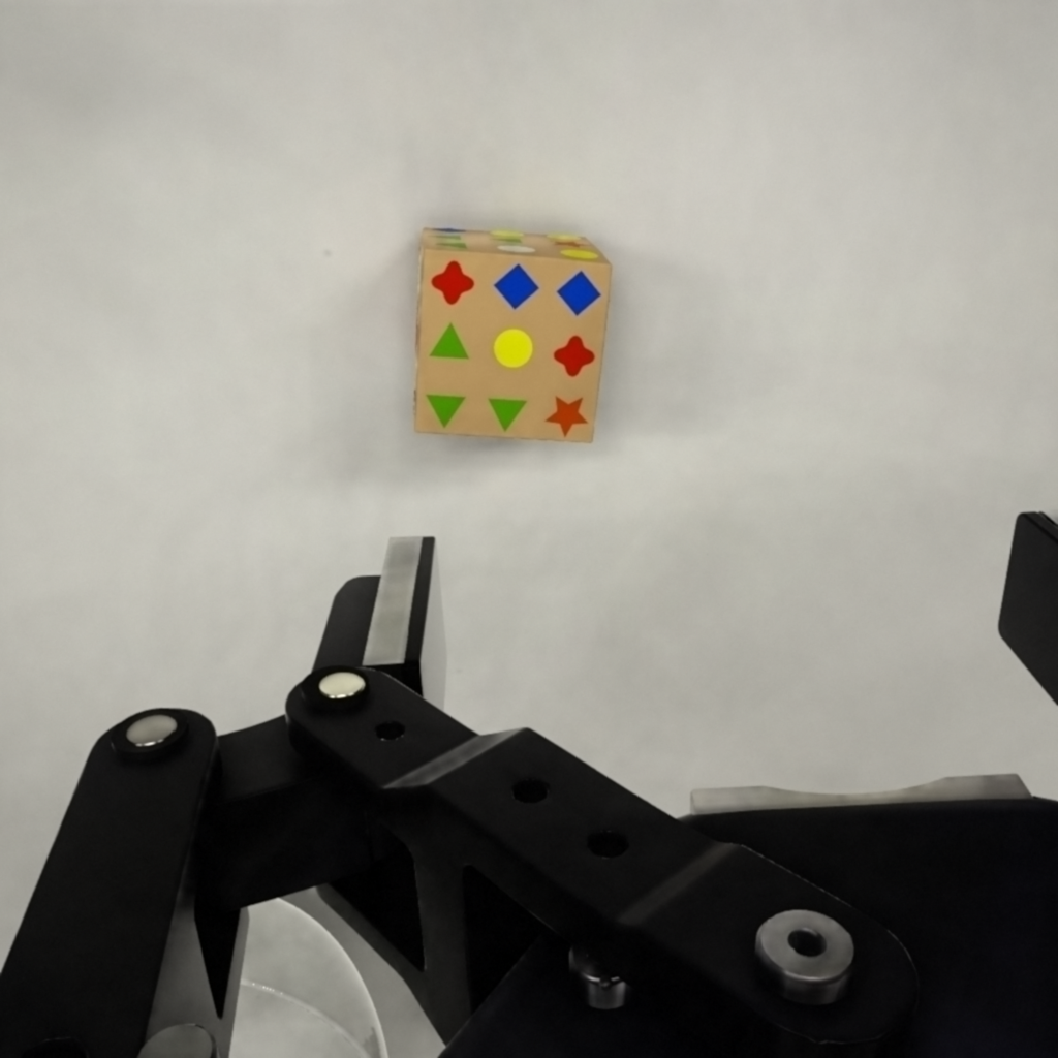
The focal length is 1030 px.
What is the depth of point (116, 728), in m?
0.104
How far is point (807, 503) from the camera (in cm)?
38.4
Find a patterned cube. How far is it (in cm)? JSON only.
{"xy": [511, 294], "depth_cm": 29.0}
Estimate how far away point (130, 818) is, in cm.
9.4
